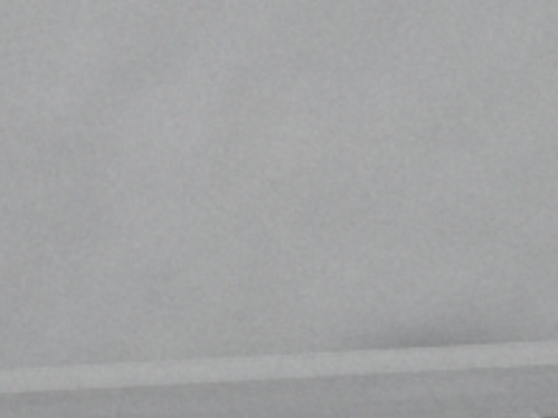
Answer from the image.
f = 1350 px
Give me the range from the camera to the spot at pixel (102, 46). about 166 mm
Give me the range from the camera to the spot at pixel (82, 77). about 167 mm
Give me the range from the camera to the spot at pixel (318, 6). about 167 mm
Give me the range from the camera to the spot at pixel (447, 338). about 178 mm
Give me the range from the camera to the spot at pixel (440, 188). about 173 mm
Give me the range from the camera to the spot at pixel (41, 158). about 169 mm
